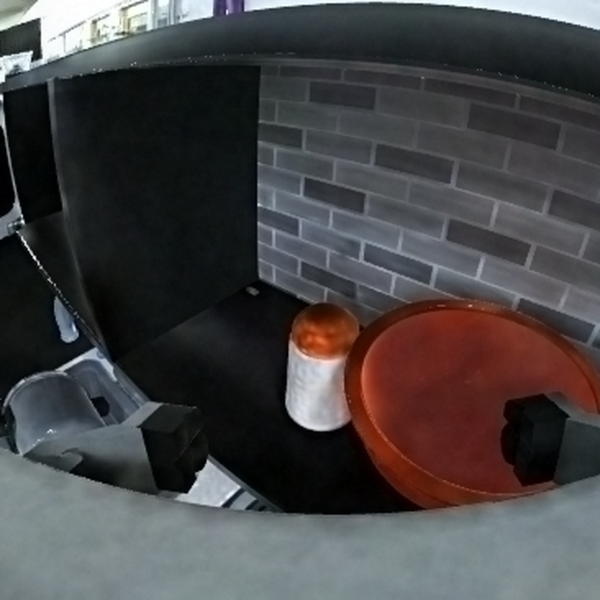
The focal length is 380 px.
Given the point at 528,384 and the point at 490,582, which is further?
the point at 528,384

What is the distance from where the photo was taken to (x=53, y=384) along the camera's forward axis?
1.242 ft

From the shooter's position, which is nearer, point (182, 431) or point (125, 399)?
point (182, 431)

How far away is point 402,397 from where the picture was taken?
17.2cm

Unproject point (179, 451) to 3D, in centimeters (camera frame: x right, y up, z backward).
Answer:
(-2.8, -3.6, -8.1)

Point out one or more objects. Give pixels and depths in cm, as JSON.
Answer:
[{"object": "white shaker", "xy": [309, 402], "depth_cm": 16.1}]

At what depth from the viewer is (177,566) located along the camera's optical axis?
0.105ft

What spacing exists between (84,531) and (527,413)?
0.085 meters

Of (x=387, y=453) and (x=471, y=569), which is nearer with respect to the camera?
(x=471, y=569)

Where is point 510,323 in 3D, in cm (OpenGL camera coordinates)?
(9.9, -1.4, -16.0)

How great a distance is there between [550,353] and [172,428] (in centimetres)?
15.7

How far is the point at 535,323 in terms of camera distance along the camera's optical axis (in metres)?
0.152

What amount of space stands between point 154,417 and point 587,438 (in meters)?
0.098

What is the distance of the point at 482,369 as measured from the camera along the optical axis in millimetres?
173

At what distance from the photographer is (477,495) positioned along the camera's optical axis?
88mm

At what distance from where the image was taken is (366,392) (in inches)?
5.89

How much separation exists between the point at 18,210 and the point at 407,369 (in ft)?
1.387

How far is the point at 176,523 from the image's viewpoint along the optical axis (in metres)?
0.038
